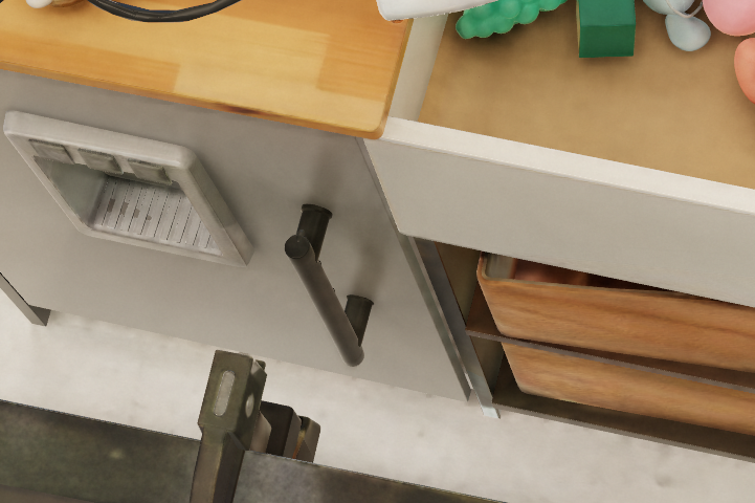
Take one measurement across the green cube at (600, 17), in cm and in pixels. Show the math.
Real size ≈ 3.0 cm
Edge pixels: (577, 18), (635, 17)
Size in the image = √((635 - 577)² + (18 - 17)²) = 58 px
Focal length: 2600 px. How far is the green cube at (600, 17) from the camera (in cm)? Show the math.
Depth = focal length · real size / size in the image = 2600 · 3.0 / 58 = 134.5 cm
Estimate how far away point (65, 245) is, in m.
1.64
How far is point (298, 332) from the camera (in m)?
1.70
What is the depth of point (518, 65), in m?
1.37
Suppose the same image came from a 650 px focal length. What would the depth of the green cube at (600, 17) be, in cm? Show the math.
Depth = focal length · real size / size in the image = 650 · 3.0 / 58 = 33.6 cm
